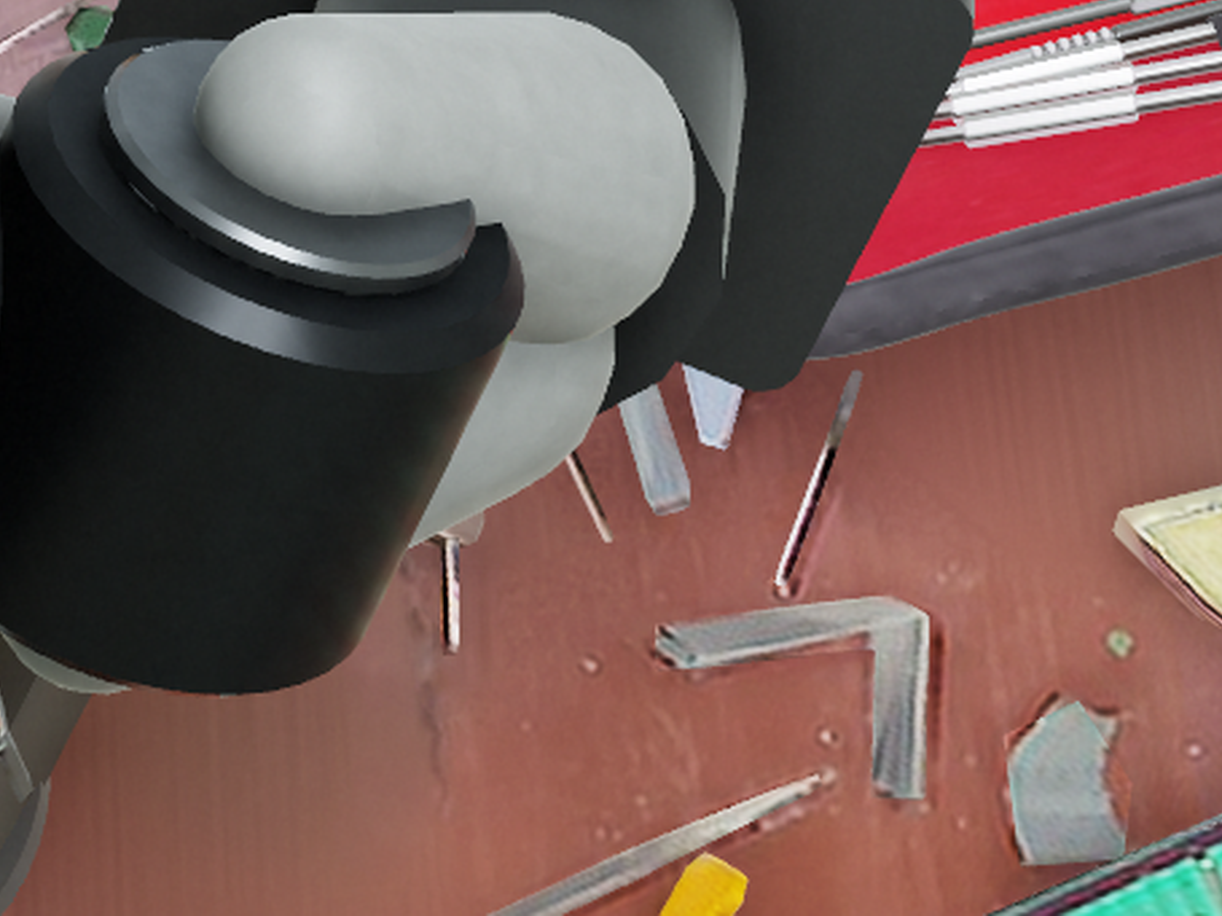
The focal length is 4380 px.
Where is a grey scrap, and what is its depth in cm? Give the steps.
Location: (1089, 812)
Endpoints: (1060, 709), (1079, 861)
Size in pixels = √((1079 − 1060)² + (861 − 709)²) = 153 px
True size ≈ 2.5 cm
Distance from the camera = focal length × true size ÷ size in pixels = 4380 × 2.5 ÷ 153 = 71.6 cm
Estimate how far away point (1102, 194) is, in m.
0.698
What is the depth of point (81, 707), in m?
0.692
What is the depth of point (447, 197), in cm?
46.7
